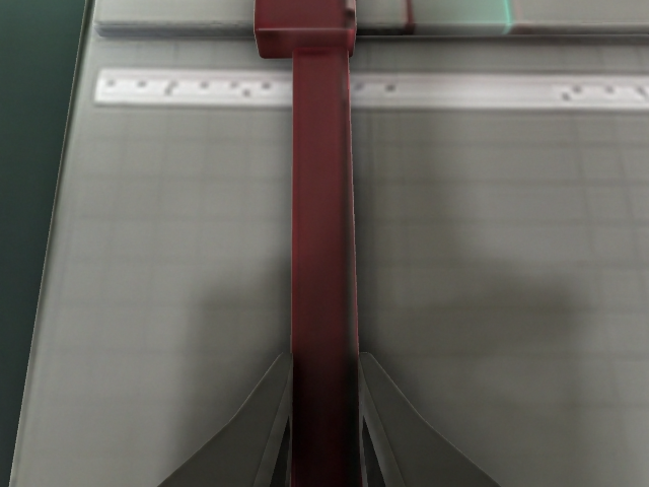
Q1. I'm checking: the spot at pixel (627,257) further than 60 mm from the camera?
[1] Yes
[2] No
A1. [1] Yes

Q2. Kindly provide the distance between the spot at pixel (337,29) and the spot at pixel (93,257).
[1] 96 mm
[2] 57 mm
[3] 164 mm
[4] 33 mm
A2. [1] 96 mm

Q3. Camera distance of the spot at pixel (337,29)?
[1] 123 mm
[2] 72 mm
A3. [1] 123 mm

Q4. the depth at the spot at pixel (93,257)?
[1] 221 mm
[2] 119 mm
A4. [2] 119 mm

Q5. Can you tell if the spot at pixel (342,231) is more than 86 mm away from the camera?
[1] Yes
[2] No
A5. [1] Yes

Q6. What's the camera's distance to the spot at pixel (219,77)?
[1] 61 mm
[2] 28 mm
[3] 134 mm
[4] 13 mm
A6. [3] 134 mm

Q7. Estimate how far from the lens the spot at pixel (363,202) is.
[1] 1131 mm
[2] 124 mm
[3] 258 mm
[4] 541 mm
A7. [2] 124 mm

